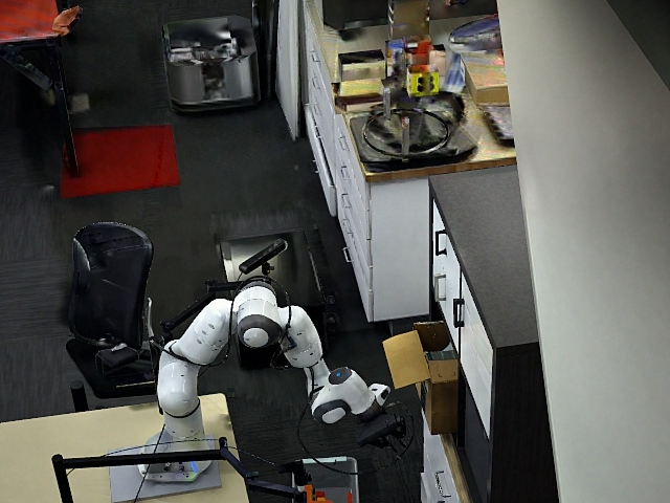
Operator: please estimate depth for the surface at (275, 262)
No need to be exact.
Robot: 5.7 m.
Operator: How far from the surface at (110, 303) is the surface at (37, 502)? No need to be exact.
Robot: 1.0 m.
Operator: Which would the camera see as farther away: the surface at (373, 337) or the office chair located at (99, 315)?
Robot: The surface at (373, 337).
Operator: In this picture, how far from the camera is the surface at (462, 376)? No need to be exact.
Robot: 3.8 m.
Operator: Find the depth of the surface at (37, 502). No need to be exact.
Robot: 3.9 m.
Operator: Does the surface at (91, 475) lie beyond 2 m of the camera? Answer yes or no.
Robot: Yes.
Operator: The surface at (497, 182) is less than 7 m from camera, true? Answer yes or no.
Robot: Yes.
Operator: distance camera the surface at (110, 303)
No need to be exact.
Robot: 4.8 m.
